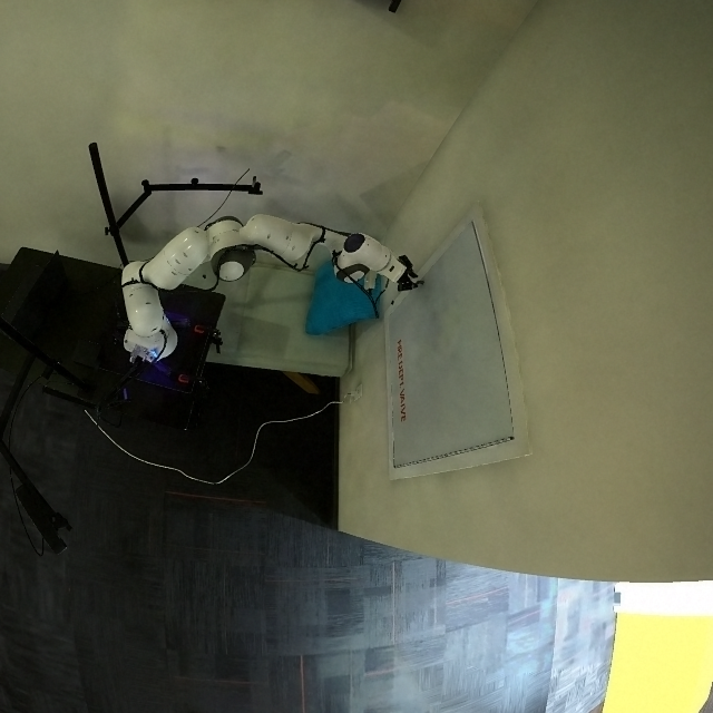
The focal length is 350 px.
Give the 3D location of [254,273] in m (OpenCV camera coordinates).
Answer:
(-0.590, -0.481, 1.941)

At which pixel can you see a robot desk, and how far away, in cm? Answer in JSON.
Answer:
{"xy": [95, 352], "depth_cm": 108.6}

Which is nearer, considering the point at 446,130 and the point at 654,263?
the point at 654,263

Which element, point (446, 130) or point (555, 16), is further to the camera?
point (446, 130)

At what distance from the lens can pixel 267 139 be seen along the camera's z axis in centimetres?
122.5

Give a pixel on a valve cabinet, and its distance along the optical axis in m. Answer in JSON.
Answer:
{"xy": [521, 439], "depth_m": 0.707}

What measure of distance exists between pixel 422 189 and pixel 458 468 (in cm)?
112.5

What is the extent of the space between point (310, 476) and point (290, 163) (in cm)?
171.8

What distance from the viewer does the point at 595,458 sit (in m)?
0.520

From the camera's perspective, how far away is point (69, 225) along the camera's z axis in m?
1.493

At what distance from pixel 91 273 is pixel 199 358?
69.1 centimetres

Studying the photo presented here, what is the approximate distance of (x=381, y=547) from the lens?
2.008 meters

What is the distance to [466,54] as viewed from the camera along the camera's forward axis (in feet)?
2.811

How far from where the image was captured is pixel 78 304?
1.168m

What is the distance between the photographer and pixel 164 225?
163.5 centimetres

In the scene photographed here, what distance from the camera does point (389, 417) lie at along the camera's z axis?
1416 millimetres

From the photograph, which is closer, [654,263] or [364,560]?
[654,263]

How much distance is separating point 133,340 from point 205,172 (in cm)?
82.5

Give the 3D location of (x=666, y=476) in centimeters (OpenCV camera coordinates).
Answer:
(48.2, 18.6, 37.3)
